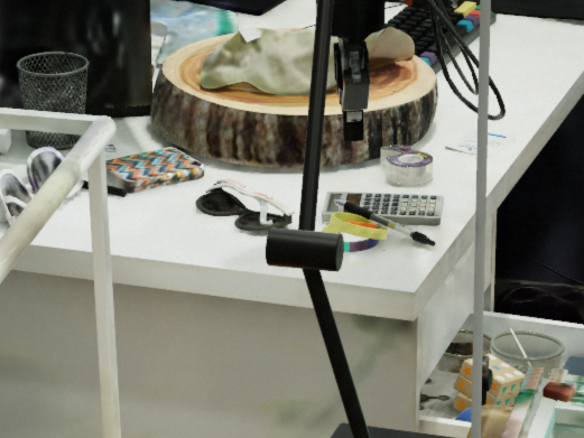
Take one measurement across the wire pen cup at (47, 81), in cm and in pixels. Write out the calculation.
Physical span ≈ 8.0 cm
Edge pixels: (19, 79), (86, 84)
Span in pixels = √((86 - 19)² + (84 - 79)²) = 67 px
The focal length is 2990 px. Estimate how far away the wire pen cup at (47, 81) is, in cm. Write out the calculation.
Distance from the camera = focal length × physical span / span in pixels = 2990 × 8.0 / 67 = 357.0 cm
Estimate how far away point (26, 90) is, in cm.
357.8
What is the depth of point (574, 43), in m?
3.953
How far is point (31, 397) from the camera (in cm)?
346.0
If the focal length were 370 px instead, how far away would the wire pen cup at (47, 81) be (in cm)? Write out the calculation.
Distance from the camera = focal length × physical span / span in pixels = 370 × 8.0 / 67 = 44.2 cm
